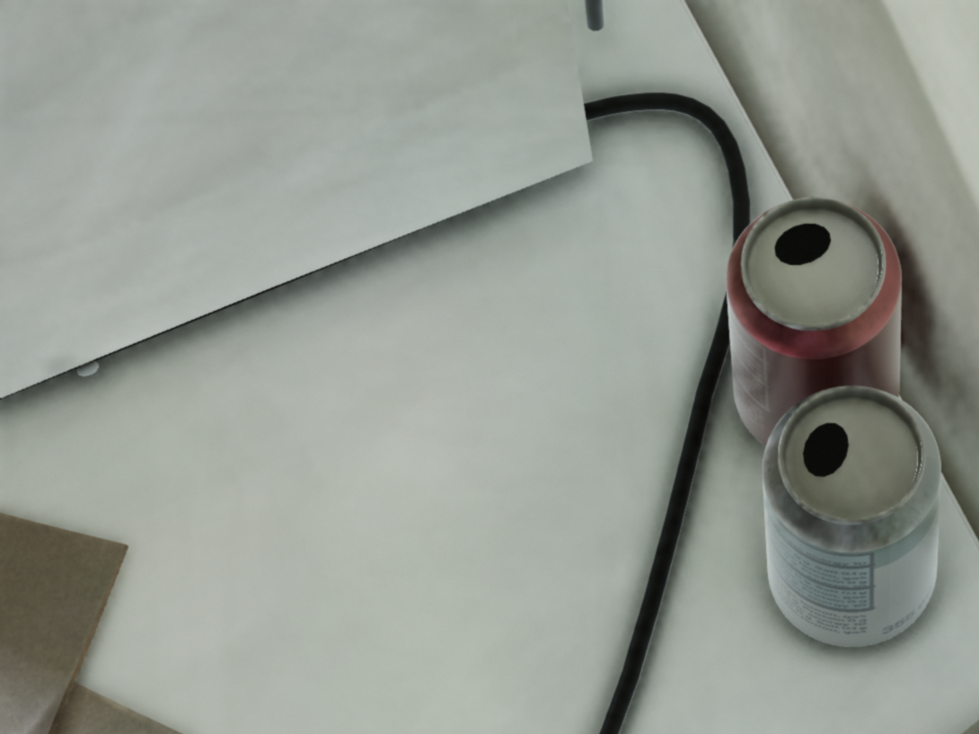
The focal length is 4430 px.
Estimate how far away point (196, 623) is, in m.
1.746
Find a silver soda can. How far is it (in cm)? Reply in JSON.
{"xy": [836, 531], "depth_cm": 161.8}
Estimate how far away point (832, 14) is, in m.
1.609
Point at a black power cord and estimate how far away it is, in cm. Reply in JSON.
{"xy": [667, 536], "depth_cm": 173.8}
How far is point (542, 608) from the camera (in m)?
1.739
